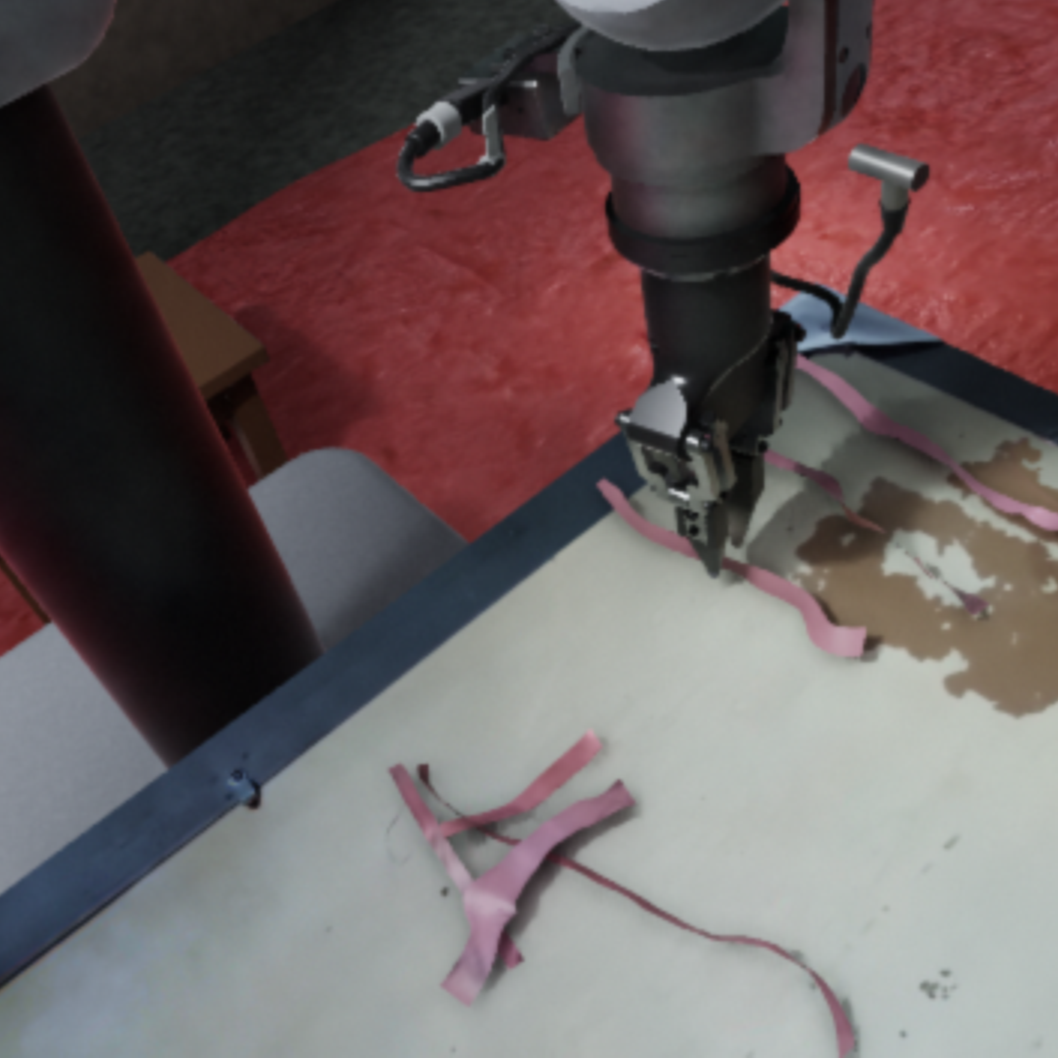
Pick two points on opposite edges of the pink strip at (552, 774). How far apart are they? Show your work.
Real size ≈ 7.2 cm
Edge pixels: (465, 829), (602, 744)
Size in the image = √((602 - 465)² + (829 - 744)²) = 161 px
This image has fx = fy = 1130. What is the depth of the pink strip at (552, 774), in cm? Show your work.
Distance = focal length × real size / size in the image = 1130 × 7.2 / 161 = 50.5 cm
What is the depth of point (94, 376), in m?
0.491
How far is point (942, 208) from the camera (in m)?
1.513
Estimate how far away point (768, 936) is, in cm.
43.9
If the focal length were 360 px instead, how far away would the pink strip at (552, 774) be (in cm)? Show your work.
Distance = focal length × real size / size in the image = 360 × 7.2 / 161 = 16.1 cm
